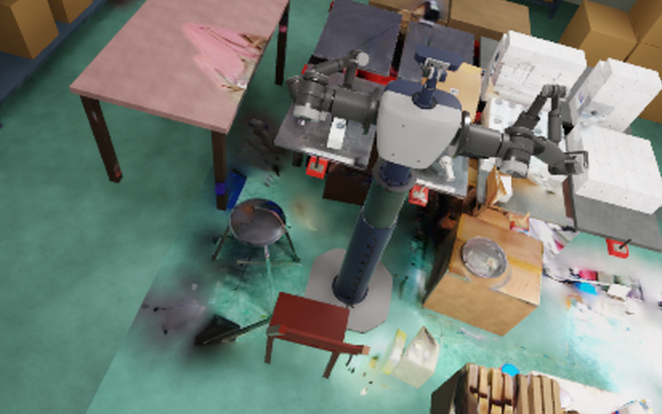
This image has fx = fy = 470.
What depth does the camera see the round grey container at column 473, row 246 at?
2.49 m.
Estimate how far the spot at pixel column 71, row 334 lies from the spot at pixel column 464, row 44 in the physical scene.
2.78 m.
Tell me the distance from the camera to the stool at column 249, row 225.
2.41 m.
